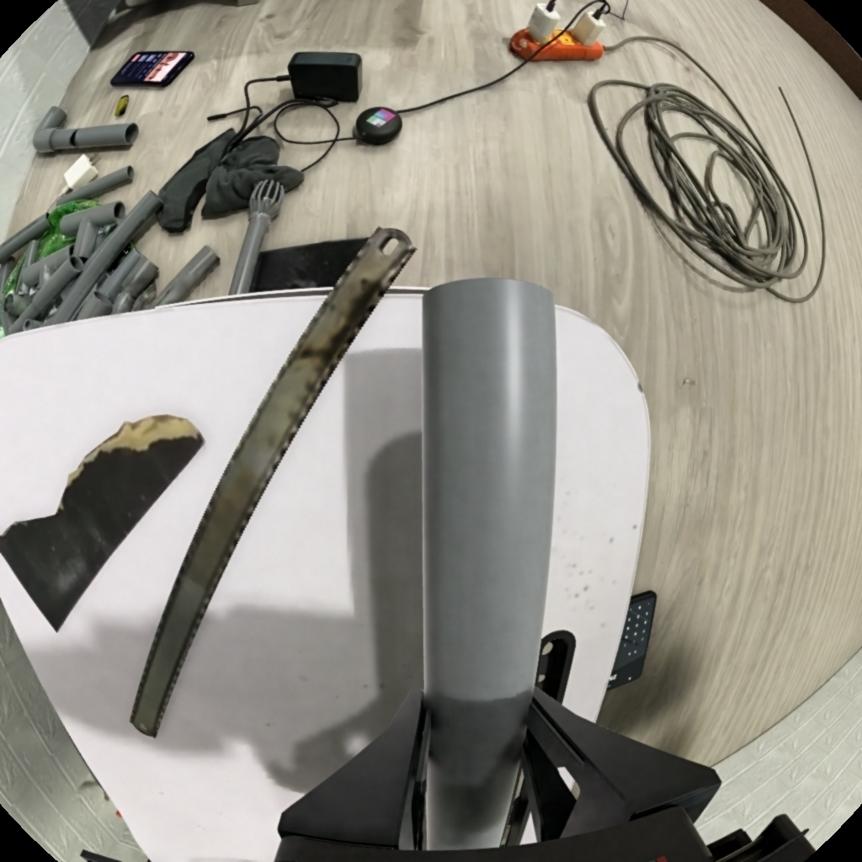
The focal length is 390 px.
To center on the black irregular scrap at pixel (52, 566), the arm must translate left.
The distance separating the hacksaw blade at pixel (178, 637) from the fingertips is 5.4in.
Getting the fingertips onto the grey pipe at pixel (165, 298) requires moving 11.8in left, 8.7in up and 9.4in forward.
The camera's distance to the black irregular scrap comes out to 5.1in.
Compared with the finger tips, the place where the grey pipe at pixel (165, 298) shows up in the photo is higher.
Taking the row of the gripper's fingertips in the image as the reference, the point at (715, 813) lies below it.
